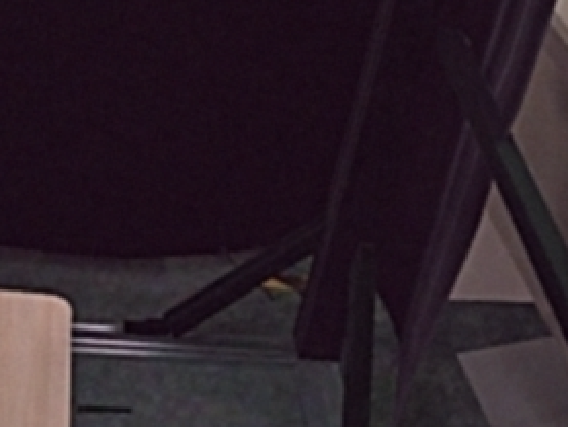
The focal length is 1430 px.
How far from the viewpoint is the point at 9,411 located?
60.37 inches

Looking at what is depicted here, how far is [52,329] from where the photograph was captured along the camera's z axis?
1.661m

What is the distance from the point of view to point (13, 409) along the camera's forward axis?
1.537 meters

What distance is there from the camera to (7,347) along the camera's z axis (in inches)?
63.69

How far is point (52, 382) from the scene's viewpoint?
1585 mm

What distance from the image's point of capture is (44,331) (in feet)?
5.429

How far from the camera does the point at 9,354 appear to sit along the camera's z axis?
161.0cm
